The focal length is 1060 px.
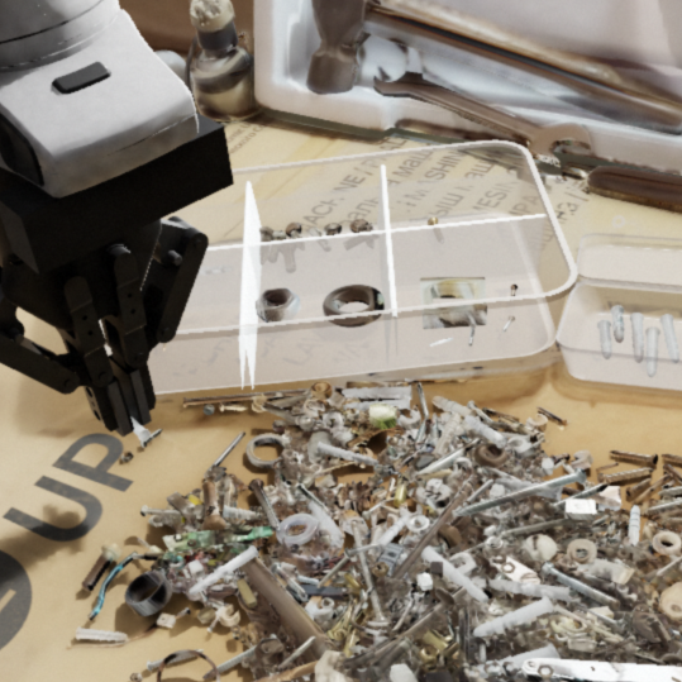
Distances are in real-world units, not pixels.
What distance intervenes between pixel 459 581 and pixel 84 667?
0.608 feet

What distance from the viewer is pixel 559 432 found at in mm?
605

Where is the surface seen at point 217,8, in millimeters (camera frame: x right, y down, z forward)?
(-102, -267, 885)

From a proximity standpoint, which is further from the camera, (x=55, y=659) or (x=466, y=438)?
(x=466, y=438)

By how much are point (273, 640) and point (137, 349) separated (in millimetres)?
159

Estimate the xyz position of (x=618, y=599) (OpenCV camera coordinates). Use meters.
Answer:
(0.130, 0.122, 0.502)

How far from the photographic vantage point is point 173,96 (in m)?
0.398

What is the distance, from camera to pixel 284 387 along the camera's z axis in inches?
25.49

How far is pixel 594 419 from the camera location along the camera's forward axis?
61.1cm

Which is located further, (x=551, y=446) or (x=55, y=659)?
(x=551, y=446)

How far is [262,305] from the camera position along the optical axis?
68.9 centimetres

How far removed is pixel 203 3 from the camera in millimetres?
905

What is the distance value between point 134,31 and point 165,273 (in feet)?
0.457

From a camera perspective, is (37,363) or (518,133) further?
(518,133)

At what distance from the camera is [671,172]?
79.1 centimetres

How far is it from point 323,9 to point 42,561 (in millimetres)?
527

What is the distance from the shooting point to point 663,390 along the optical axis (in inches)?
24.70
